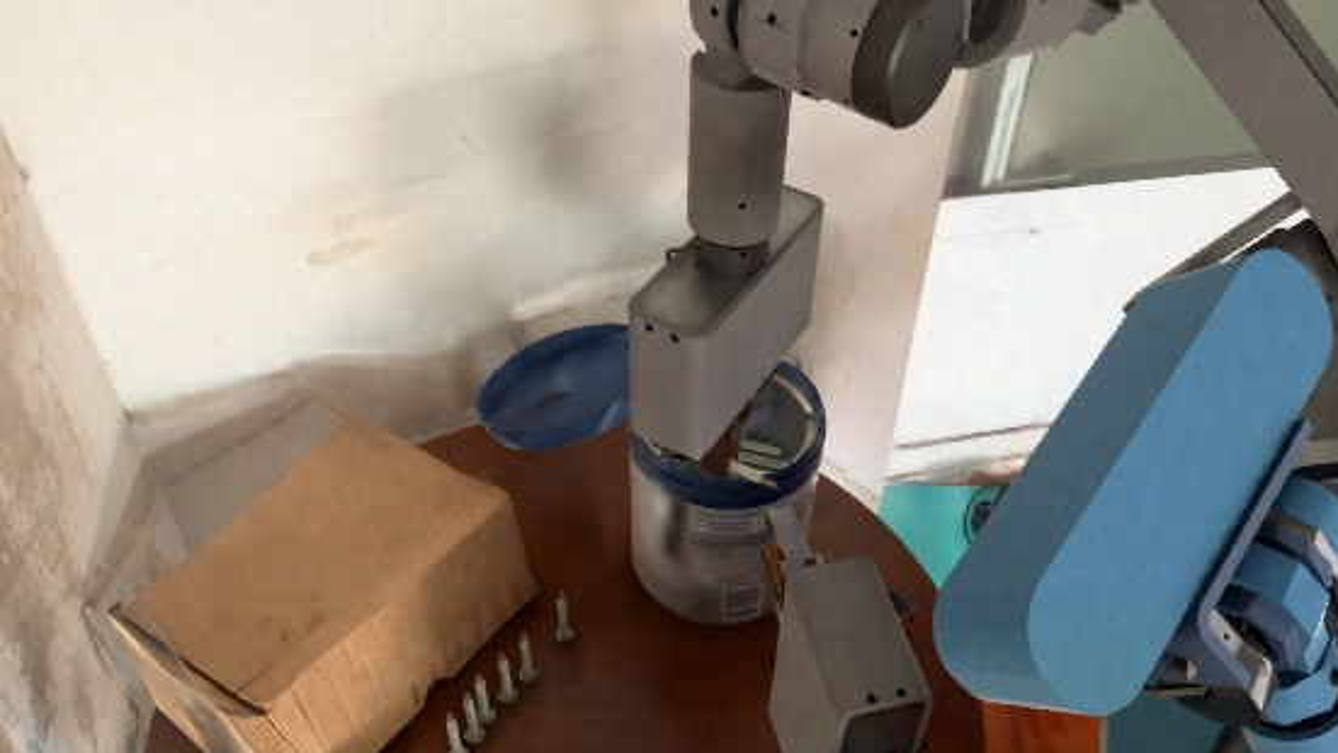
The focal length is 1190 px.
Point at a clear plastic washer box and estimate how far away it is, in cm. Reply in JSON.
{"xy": [144, 751], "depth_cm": 64.9}
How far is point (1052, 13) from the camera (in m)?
0.619
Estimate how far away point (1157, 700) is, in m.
0.473
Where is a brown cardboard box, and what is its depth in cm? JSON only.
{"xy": [275, 630], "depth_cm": 72.3}
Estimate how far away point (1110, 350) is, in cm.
36.1
